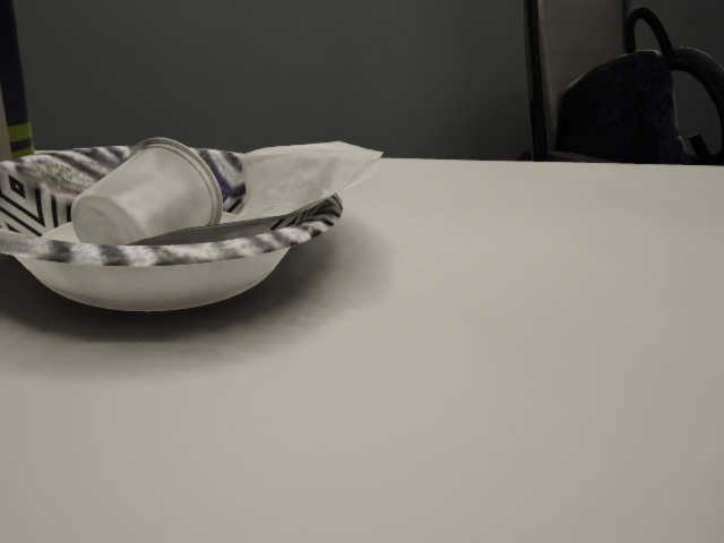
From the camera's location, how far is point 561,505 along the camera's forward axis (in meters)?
0.14

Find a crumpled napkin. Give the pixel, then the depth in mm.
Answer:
[286,175], 248 mm

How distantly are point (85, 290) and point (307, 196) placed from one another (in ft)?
0.33

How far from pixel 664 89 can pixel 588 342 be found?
0.96 metres

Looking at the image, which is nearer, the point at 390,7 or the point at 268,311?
the point at 268,311

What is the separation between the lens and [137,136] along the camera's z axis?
130.0cm

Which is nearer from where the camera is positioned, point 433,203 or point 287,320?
point 287,320

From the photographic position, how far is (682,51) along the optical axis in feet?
3.17

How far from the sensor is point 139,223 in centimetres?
20.3

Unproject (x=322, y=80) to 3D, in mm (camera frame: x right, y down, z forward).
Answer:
(-104, -506, 1404)

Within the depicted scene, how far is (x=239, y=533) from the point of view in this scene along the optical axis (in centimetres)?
11.7

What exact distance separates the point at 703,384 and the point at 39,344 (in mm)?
233

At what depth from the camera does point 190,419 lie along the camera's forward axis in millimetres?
149

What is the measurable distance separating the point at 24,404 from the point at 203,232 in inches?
3.02

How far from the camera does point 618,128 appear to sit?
1.00 m

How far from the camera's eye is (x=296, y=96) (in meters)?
1.40

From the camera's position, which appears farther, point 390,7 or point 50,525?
point 390,7

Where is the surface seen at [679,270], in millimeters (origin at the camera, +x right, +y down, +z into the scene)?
(181, 0, 301)
